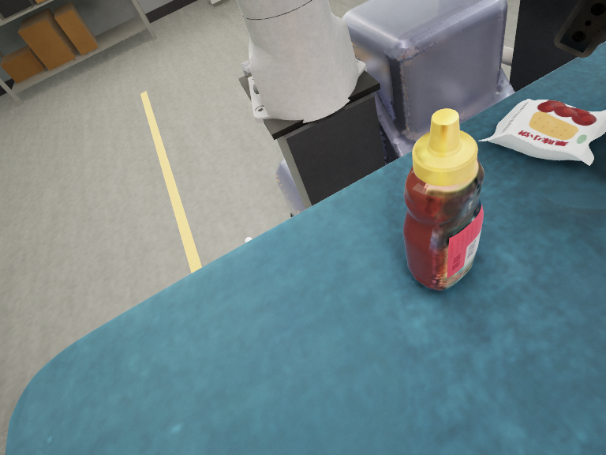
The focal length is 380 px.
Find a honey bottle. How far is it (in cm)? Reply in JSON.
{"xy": [454, 208], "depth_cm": 24.9}
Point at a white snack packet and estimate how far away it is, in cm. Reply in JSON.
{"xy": [532, 133], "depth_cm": 38.4}
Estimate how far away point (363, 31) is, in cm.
62.7
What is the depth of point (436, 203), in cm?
24.5
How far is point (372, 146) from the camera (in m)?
0.604
